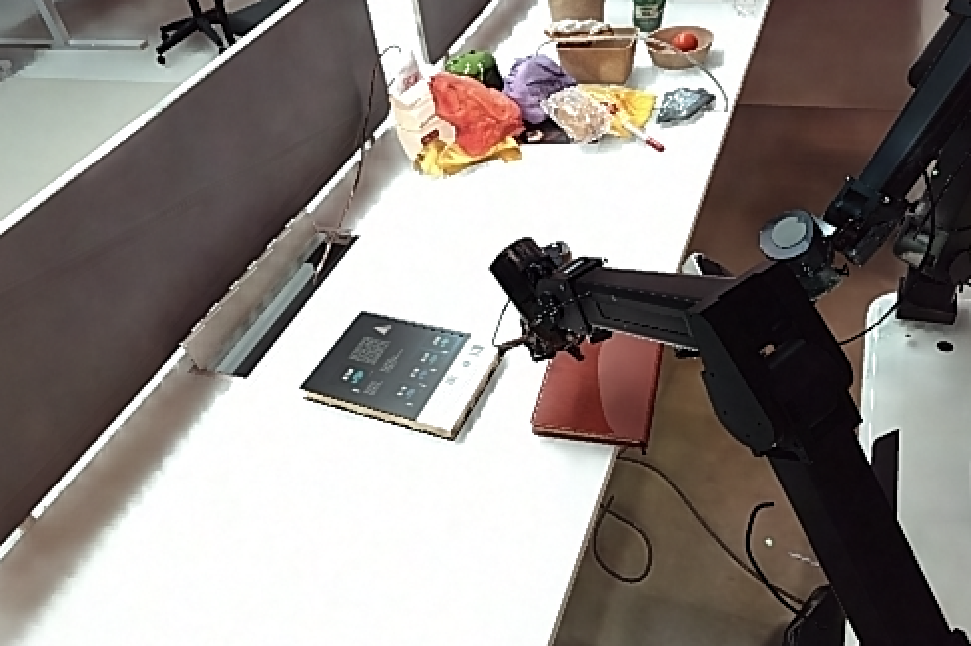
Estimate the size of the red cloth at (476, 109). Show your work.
Actual span ≈ 16.0 cm
Endpoints: (454, 73), (498, 145)
Span in the image = sqrt((498 - 454)^2 + (145 - 73)^2) = 84 px
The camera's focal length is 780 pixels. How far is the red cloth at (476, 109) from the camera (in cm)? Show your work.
Distance = focal length * actual span / span in the image = 780 * 16.0 / 84 = 148.6 cm
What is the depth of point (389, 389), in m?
1.079
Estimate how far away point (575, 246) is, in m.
1.288
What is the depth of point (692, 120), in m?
1.519
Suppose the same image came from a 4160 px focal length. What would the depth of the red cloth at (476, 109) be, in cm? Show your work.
Distance = focal length * actual span / span in the image = 4160 * 16.0 / 84 = 792.4 cm
